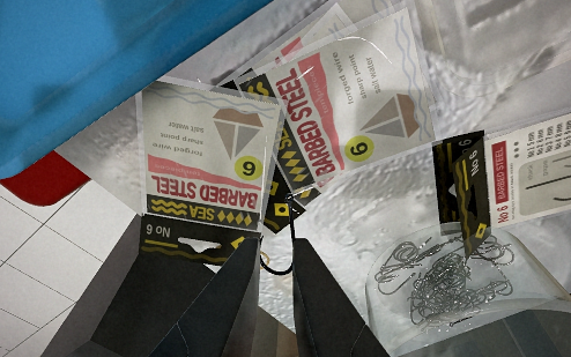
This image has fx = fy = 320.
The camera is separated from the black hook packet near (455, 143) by 17.2 cm.
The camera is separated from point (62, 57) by 15.2 cm.
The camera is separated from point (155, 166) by 16.8 cm.
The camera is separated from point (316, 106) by 15.4 cm.
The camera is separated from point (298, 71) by 14.5 cm.
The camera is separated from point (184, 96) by 14.8 cm.
